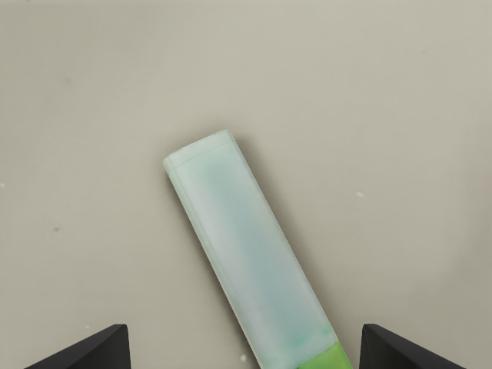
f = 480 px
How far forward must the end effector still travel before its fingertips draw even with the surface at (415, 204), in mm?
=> Roughly 87 mm ahead of the tips.
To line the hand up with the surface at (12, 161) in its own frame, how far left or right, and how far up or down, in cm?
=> Move 7.8 cm left and 2.5 cm up.
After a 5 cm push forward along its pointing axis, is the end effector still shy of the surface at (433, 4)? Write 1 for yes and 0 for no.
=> 1
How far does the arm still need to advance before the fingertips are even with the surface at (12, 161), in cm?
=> Approx. 6.6 cm.
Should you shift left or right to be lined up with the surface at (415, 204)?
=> Right, that's it.
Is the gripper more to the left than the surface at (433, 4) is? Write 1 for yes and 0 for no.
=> 1
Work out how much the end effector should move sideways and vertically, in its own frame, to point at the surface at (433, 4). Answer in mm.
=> It's 79 mm right and 78 mm up in the gripper's frame.
